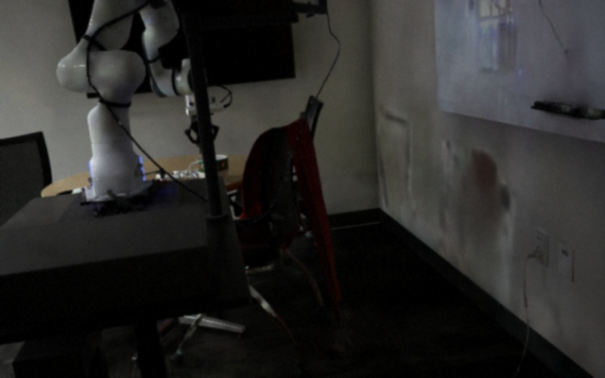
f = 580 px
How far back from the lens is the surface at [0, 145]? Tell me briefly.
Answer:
Roughly 252 cm.
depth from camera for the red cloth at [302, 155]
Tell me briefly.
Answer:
214 cm from the camera.
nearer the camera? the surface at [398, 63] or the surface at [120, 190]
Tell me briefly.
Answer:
Should be the surface at [120, 190].
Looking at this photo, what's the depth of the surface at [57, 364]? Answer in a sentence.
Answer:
It's 85 cm away.
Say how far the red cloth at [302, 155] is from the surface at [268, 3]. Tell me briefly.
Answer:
Just about 156 cm.
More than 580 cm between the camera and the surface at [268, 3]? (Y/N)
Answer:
N
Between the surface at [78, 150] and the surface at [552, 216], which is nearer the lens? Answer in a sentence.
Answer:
The nearer one is the surface at [552, 216].
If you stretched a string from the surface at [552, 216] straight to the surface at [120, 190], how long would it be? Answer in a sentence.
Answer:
My estimate is 139 cm.
